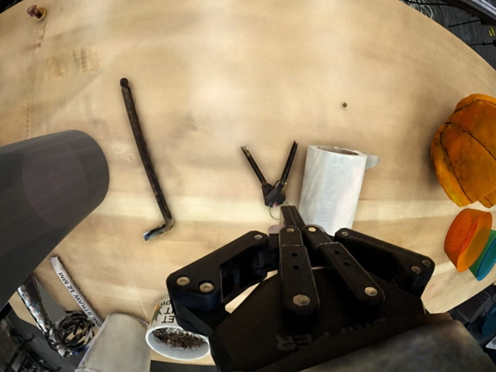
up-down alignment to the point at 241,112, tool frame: up by 77 millimeters
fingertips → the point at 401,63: 225 millimeters
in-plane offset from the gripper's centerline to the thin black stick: left by 129 millimeters; up by 60 millimeters
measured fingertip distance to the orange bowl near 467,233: 326 millimeters
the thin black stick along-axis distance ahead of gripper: 41 millimeters
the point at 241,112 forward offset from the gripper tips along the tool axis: 58 millimeters
